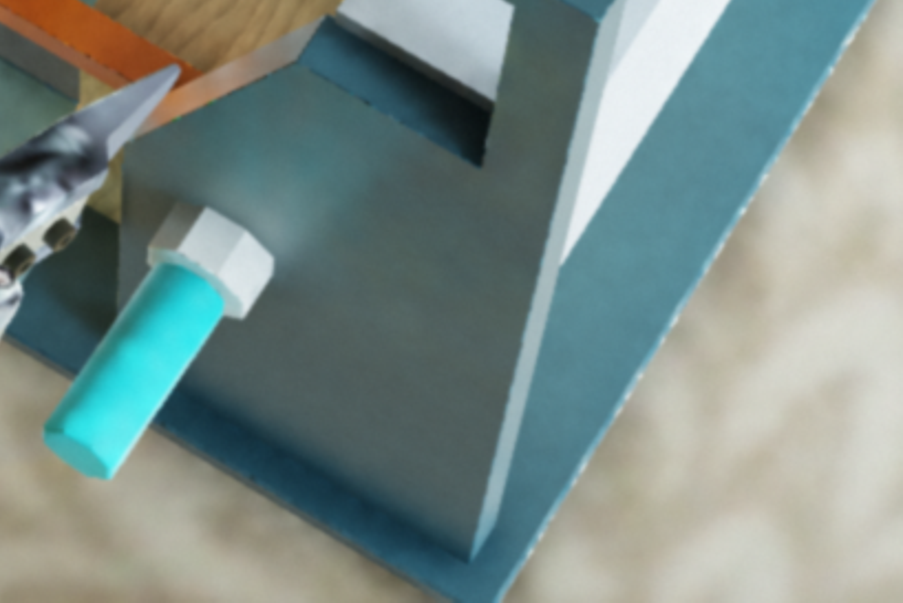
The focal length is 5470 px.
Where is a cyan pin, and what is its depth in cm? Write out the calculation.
Pixel: (137, 361)
Edge pixels: (68, 465), (198, 275)
Apparent span = sqrt((198 - 68)^2 + (465 - 275)^2) = 230 px
True span: about 4.8 cm
Depth = focal length * true span / apparent span = 5470 * 4.8 / 230 = 114.2 cm
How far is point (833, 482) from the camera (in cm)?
127.6
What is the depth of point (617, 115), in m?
1.09
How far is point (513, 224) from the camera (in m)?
1.06
